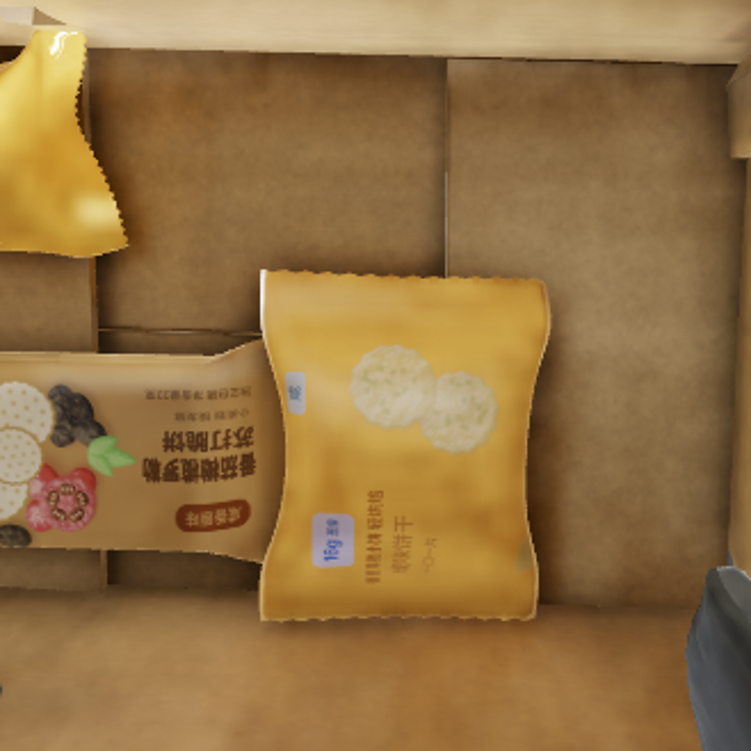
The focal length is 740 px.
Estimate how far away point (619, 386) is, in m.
0.211
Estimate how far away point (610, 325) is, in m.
0.209
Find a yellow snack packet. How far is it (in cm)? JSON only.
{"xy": [430, 361], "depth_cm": 19.4}
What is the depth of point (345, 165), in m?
0.209
